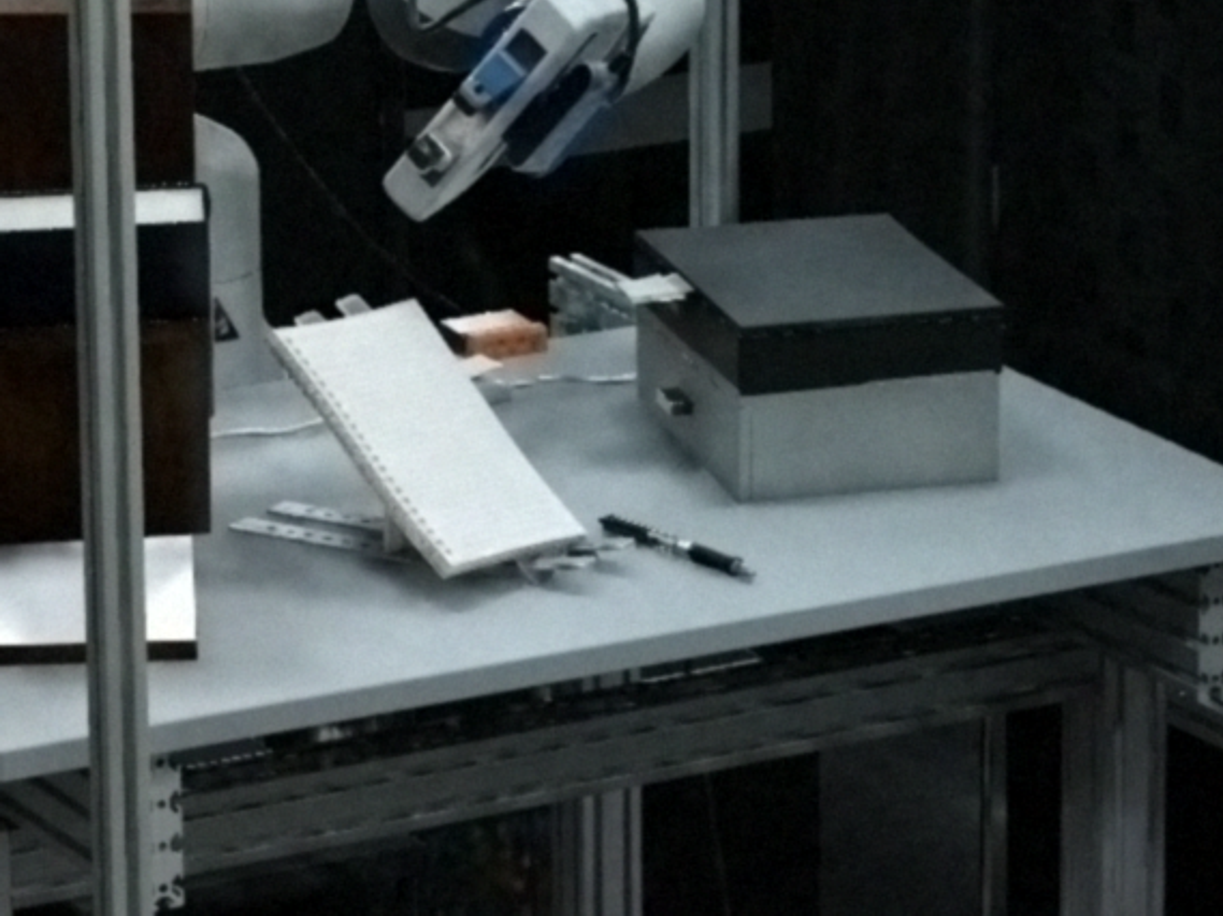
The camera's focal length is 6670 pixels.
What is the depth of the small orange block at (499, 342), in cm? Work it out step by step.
Physical span ~ 6.0 cm
Edge pixels: (464, 348), (547, 336)
Span in pixels = sqrt((547 - 464)**2 + (348 - 336)**2) = 84 px
Depth = focal length * physical span / span in pixels = 6670 * 6.0 / 84 = 476.4 cm
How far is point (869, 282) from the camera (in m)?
4.263
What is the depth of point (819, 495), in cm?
420.3
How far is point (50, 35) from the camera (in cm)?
380.4
